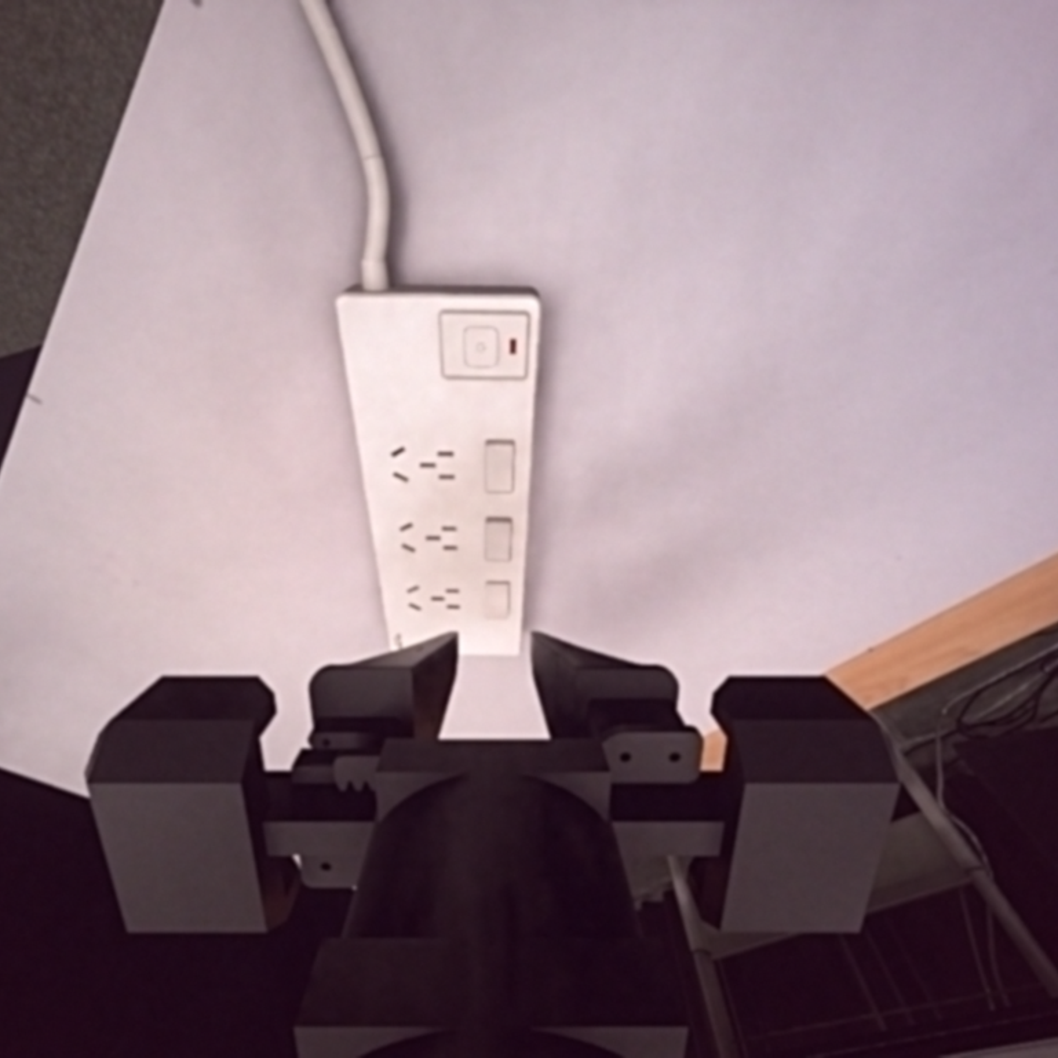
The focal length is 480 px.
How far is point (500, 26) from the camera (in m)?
0.174
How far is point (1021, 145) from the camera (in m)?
0.189
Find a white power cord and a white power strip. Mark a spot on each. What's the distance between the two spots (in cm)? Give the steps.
White power cord: at (328, 28), depth ≈ 16.8 cm
White power strip: at (475, 436), depth ≈ 23.4 cm
Offset in the image plane ≈ 13.8 cm
Depth offset = 23.4 - 16.8 = 6.6 cm
Distance = √(offset in the image plane² + depth offset²) = √(13.8² + 6.6²) = 15.3 cm
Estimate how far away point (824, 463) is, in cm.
26.8
